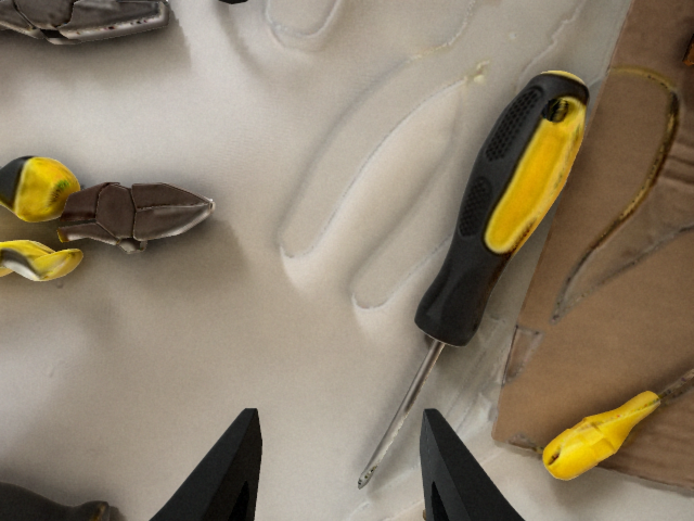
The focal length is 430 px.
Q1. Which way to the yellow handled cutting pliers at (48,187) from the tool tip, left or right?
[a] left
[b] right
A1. a

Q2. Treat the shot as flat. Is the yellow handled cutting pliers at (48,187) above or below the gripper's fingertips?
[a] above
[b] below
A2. a

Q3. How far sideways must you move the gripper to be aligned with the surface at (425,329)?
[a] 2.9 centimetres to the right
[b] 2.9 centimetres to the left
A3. a

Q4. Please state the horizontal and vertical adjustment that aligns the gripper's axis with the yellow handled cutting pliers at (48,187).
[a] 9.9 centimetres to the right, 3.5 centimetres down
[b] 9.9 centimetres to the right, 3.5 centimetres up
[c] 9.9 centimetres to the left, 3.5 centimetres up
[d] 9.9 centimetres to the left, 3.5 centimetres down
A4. c

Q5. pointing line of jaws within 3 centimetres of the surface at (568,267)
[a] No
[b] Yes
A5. a

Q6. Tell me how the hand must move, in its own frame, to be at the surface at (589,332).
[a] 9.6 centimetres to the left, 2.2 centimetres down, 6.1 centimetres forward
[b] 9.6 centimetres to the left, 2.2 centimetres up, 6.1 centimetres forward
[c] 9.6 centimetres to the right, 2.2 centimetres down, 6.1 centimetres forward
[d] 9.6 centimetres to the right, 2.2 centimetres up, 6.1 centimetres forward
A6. c

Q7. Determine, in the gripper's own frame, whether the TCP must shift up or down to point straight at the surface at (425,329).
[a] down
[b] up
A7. a

